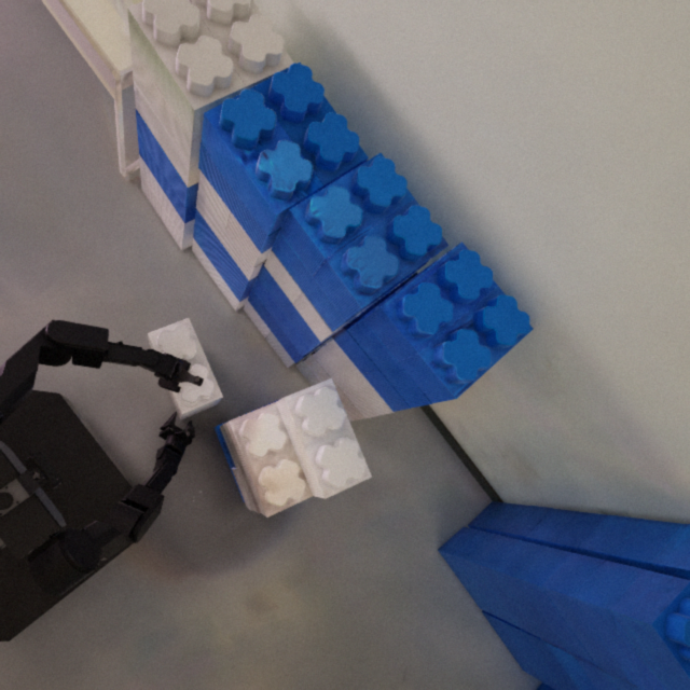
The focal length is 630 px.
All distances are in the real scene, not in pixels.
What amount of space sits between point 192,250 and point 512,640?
2000 millimetres

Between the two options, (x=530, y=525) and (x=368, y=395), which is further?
(x=530, y=525)

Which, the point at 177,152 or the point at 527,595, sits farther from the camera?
the point at 527,595

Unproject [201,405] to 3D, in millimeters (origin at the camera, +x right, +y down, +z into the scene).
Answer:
(-490, 207, 2128)

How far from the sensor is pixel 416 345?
1.559 meters

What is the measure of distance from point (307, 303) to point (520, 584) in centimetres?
112.3

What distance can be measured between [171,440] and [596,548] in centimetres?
141.0

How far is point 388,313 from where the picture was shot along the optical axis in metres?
1.554

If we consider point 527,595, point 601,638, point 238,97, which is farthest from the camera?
point 527,595

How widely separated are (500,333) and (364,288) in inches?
14.34

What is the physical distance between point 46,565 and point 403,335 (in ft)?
3.293

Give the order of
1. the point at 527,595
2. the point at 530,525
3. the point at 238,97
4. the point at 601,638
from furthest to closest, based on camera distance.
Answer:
the point at 530,525, the point at 527,595, the point at 601,638, the point at 238,97

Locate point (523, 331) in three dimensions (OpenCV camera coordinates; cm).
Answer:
(45.3, -3.4, 158.9)

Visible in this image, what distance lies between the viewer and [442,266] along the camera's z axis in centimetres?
158.0

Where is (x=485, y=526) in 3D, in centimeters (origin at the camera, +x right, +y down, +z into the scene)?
(56.1, 72.5, 249.6)

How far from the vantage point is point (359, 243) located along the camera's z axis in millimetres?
1566

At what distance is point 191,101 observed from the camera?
1.513 m

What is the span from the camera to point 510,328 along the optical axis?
1.581 metres

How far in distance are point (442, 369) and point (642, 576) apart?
0.743 m

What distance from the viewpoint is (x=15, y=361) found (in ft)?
5.388

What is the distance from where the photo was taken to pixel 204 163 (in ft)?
5.686

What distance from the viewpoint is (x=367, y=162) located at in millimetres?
1612
